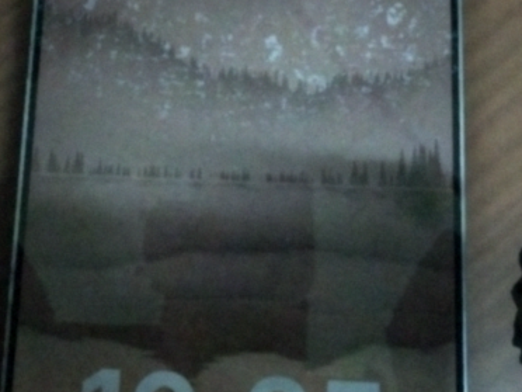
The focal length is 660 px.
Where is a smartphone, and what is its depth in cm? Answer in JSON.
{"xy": [204, 328], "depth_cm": 11.1}
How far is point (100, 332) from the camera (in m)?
0.11
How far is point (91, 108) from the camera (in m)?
0.12
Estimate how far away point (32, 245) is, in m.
0.11
